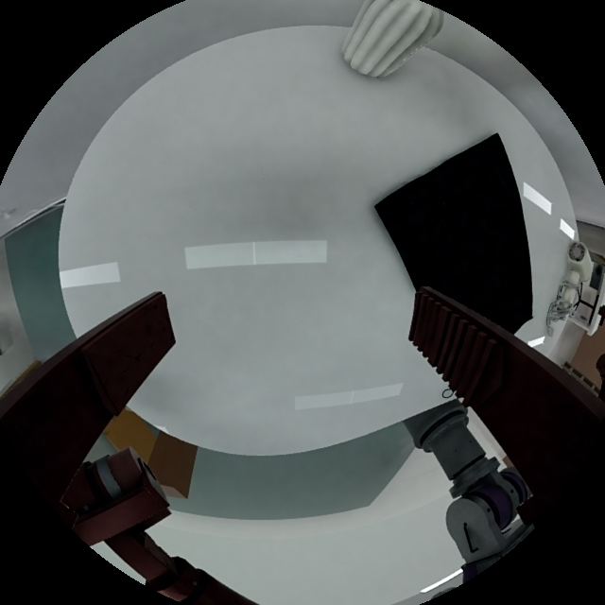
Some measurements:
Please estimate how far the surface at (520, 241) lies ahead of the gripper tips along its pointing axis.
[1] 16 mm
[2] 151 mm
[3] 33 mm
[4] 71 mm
2
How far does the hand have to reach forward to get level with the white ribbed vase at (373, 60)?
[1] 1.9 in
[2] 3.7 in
2
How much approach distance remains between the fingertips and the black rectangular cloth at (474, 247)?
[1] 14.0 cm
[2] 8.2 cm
1
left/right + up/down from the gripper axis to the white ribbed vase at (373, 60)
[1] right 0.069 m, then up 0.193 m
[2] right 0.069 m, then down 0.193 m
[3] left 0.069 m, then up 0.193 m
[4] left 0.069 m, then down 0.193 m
1
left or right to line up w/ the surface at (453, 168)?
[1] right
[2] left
1
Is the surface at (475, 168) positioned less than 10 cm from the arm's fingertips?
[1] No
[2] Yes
1
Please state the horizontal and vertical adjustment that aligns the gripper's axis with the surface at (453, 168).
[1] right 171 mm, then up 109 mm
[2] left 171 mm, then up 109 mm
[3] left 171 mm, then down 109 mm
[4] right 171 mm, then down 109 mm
1
